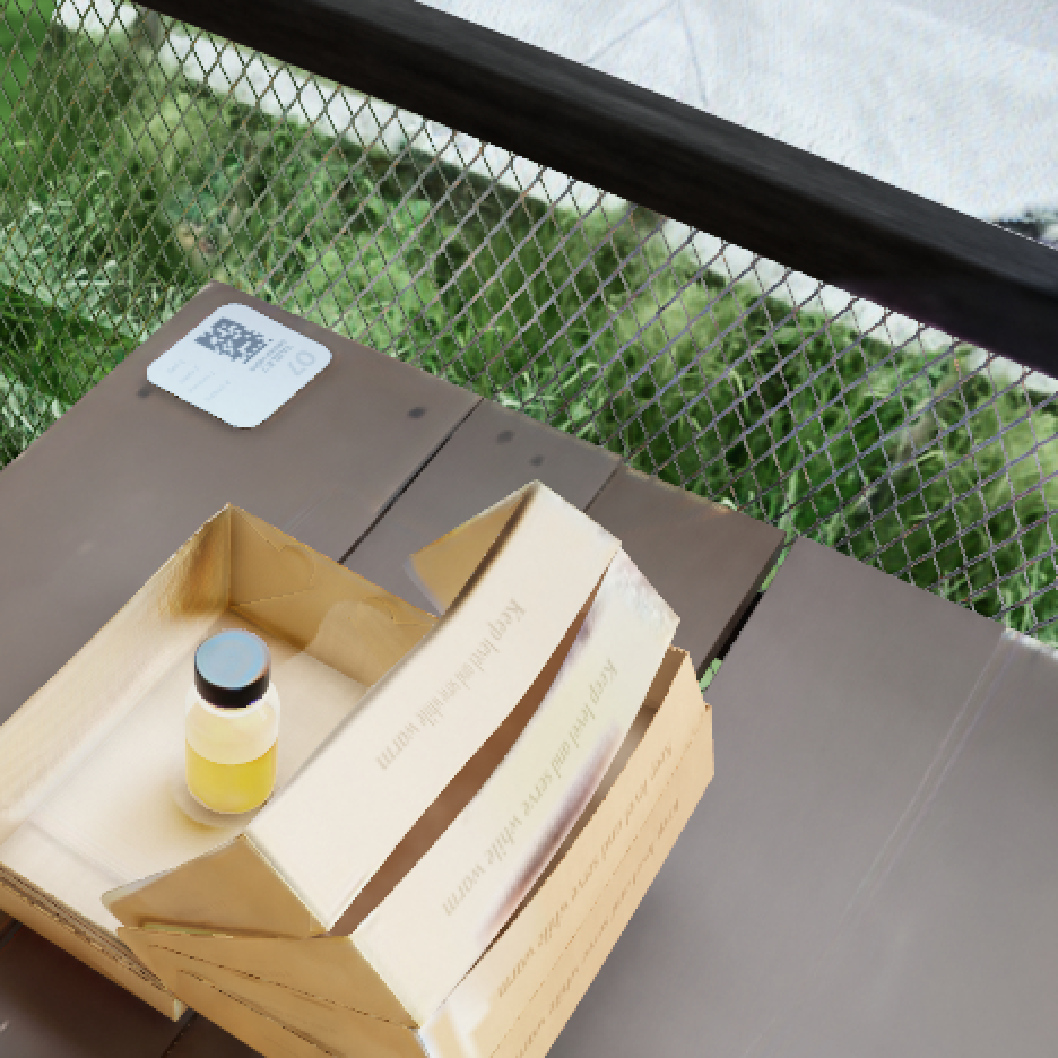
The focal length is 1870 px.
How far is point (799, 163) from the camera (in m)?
0.916
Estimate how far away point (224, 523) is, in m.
0.835
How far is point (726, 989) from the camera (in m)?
0.744
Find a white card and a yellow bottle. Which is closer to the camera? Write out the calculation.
White card: pixel (220, 358), depth ≈ 99.0 cm
Yellow bottle: pixel (243, 781), depth ≈ 76.1 cm
Comparison: 76.1 < 99.0
Closer: yellow bottle
